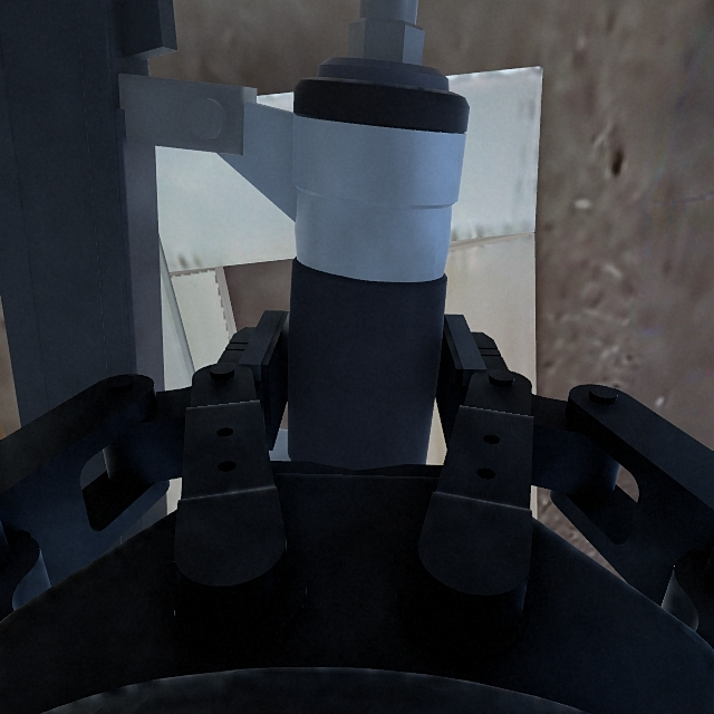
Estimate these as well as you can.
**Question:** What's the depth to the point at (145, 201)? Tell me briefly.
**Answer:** 5.5 in, roughly.

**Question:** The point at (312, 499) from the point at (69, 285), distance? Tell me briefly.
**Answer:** I'd say 3.6 in.

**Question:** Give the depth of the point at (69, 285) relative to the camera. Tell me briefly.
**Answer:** 5.5 in, roughly.

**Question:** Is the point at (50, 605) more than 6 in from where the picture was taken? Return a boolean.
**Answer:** false

